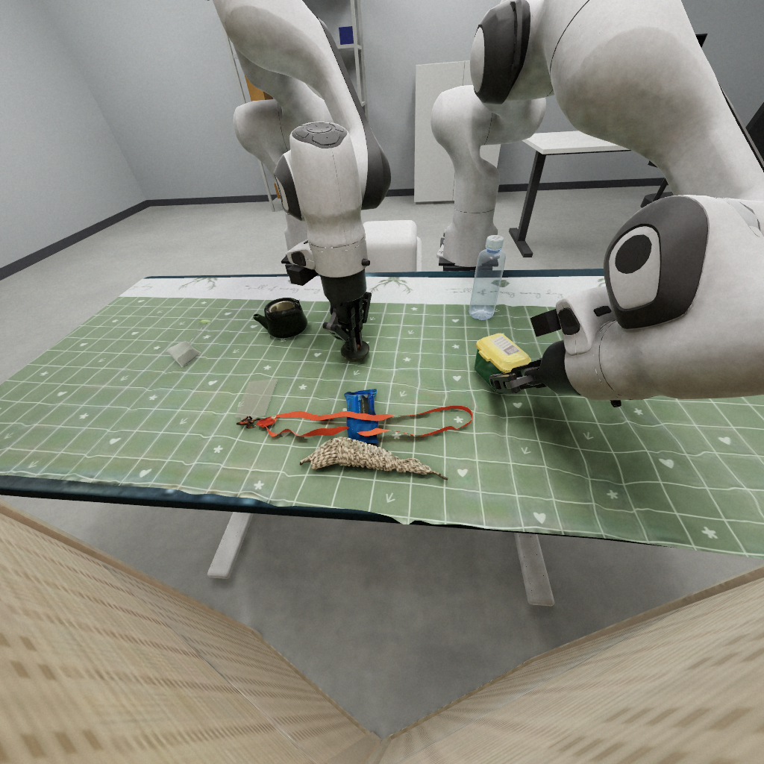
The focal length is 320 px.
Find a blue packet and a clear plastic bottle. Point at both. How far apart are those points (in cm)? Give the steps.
Blue packet: pixel (356, 401), depth: about 53.2 cm
Clear plastic bottle: pixel (483, 283), depth: about 65.9 cm
Gap across the image: about 35.0 cm
Depth gap = 65.9 - 53.2 = 12.7 cm
Distance = sqrt(gap across the image^2 + depth gap^2) = sqrt(35.0^2 + 12.7^2) = 37.2 cm
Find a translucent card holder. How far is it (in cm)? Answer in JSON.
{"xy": [251, 402], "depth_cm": 57.3}
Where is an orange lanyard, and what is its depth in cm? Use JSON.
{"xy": [288, 415], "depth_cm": 54.7}
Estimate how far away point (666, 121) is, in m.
0.327
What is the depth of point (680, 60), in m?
0.294
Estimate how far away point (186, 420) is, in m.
0.556
